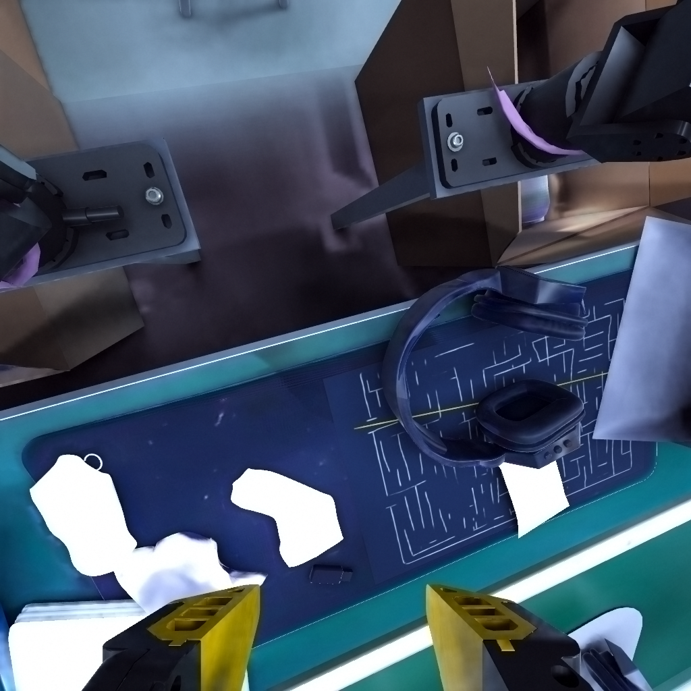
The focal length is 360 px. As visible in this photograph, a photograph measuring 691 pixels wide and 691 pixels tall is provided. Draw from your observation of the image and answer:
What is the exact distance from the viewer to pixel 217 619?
0.112 m

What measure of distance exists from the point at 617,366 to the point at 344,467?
354 mm

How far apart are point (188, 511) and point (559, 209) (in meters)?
1.073

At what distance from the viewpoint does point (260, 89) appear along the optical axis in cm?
92.7

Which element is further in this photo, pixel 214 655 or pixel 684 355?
pixel 684 355

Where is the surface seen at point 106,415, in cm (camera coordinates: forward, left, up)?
(30.4, 20.3, -5.9)

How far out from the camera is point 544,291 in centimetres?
29.1

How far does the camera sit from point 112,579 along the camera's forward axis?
1.094 ft

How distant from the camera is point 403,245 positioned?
3.386ft

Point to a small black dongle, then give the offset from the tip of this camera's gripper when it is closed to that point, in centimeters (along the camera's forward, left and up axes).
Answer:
(324, 570), offset (22.8, 2.1, -13.1)

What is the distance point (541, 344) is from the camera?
0.402 meters

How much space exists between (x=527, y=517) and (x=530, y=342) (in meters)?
0.208

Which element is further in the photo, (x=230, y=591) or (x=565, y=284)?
(x=565, y=284)

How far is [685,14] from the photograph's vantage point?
211mm

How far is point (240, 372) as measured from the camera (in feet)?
1.068

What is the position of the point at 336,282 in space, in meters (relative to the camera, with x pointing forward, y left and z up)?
(1.087, 0.028, 0.192)

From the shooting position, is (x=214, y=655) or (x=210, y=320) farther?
(x=210, y=320)

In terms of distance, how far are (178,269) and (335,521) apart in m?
0.837

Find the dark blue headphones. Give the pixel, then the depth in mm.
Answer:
(548, 417), 327 mm
